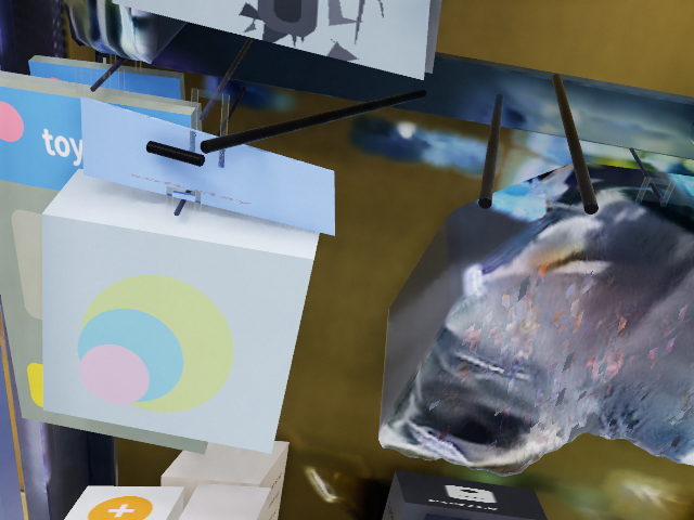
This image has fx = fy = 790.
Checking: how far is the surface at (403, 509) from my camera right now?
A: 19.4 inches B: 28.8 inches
B
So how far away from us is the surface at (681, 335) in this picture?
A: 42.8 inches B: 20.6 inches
B
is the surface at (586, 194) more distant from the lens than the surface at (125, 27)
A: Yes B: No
B
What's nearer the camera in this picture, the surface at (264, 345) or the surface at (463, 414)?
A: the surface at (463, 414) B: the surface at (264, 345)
B
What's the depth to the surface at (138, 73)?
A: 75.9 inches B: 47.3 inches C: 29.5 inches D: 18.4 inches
D
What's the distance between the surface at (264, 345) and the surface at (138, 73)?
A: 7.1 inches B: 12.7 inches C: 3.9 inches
A
